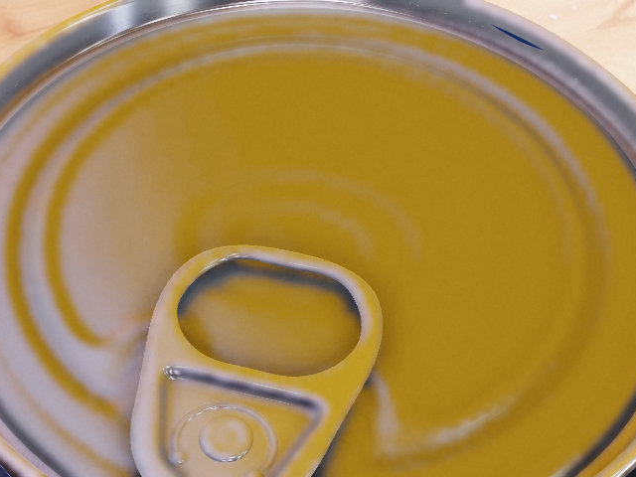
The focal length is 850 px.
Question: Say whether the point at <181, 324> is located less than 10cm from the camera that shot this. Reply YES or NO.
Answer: YES

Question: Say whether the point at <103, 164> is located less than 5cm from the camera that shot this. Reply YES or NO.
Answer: NO

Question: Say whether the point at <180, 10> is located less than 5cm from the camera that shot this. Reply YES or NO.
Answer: NO

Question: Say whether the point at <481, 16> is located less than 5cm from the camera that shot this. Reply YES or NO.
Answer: NO

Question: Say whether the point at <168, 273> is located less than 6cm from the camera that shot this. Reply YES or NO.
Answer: NO

